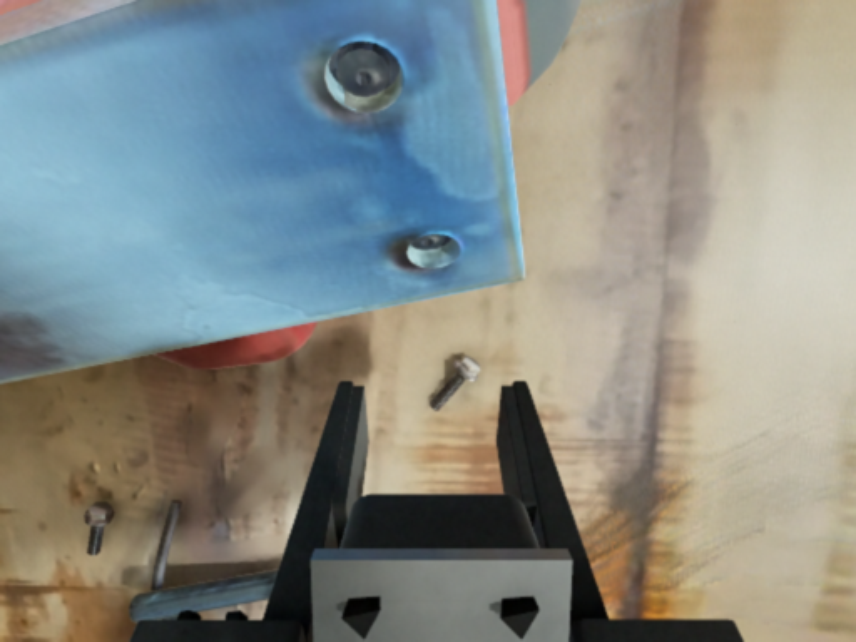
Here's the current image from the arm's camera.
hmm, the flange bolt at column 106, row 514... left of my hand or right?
Left.
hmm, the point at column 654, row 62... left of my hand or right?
Right.
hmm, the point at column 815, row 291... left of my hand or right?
Right.
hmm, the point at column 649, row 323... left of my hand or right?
Right.
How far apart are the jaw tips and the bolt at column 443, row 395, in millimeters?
Approximately 78 mm.
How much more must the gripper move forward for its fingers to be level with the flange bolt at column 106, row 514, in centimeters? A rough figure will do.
Approximately 5 cm.
